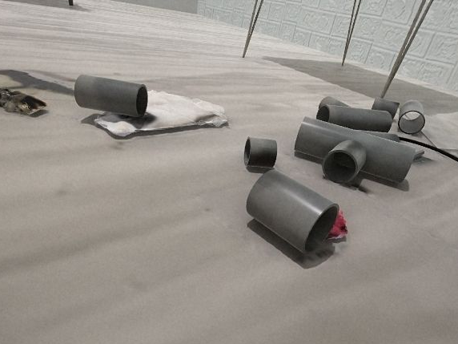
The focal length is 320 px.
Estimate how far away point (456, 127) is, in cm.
53.7
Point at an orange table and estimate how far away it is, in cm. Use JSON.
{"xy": [402, 56], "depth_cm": 52.1}
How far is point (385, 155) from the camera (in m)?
0.282
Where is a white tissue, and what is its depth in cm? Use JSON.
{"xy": [191, 113], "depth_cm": 33.6}
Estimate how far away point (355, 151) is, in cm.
26.7
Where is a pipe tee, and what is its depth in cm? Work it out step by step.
Position in the image: (345, 159)
Endpoints: (295, 142), (406, 173)
Size in the image = sqrt((406 - 295)^2 + (173 - 142)^2) = 115 px
Real size: about 10.1 cm
Distance = focal length * real size / size in the image = 320 * 10.1 / 115 = 28.1 cm
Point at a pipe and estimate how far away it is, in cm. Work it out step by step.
Position in the image: (124, 103)
Endpoints: (108, 112), (113, 79)
Size in the image = sqrt((113 - 108)^2 + (112 - 79)^2) = 33 px
Real size: about 2.9 cm
Distance = focal length * real size / size in the image = 320 * 2.9 / 33 = 28.1 cm
